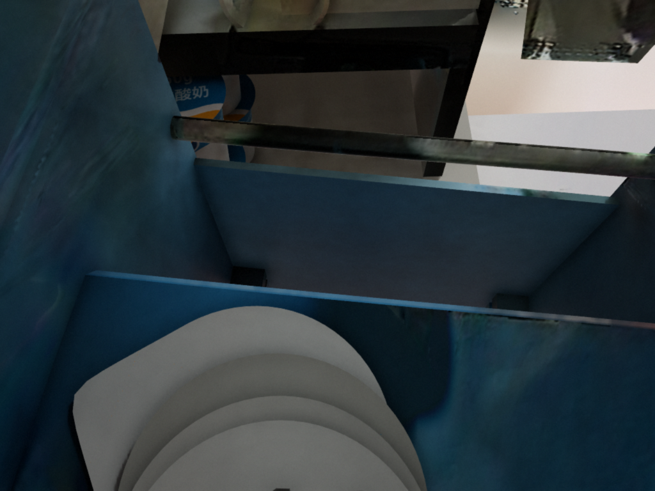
Question: The surface at (189,155) — depth?
Answer: 257 mm.

Question: As seen in the photo, which lies farther from the camera: the surface at (126,353) or the surface at (288,97)?
Answer: The surface at (288,97).

Question: For this image, determine the depth of the surface at (588,191).
Answer: 1463 mm.

Question: how far is the surface at (585,458) from the surface at (288,97) in real life
Answer: 552 mm.

